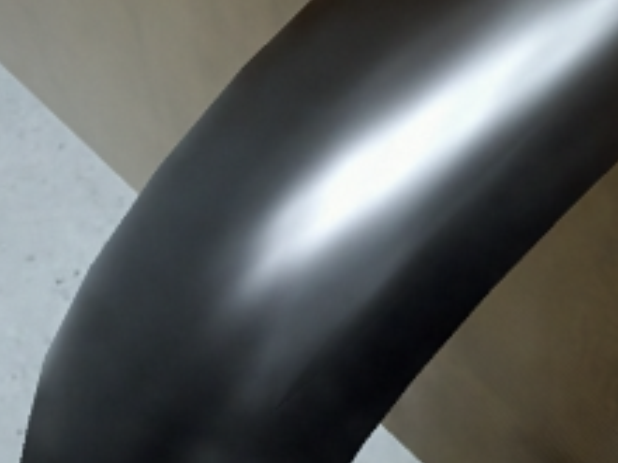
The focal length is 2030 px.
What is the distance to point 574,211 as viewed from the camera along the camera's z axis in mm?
107

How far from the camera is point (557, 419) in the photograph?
0.455 ft

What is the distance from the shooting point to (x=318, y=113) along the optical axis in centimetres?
4.5

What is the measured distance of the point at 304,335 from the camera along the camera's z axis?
4.5 centimetres

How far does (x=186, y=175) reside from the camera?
46mm

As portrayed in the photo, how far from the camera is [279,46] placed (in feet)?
0.154

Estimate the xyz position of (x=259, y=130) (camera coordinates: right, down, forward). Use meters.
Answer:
(-0.001, -0.002, 0.045)

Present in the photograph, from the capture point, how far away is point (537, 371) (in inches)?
5.28

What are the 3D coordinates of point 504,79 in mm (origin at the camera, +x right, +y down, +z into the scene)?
(4, -3, 45)

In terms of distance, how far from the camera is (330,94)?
0.045m

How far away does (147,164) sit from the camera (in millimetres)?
180

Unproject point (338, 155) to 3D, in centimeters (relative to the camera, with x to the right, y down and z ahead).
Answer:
(0.1, -0.2, 4.4)
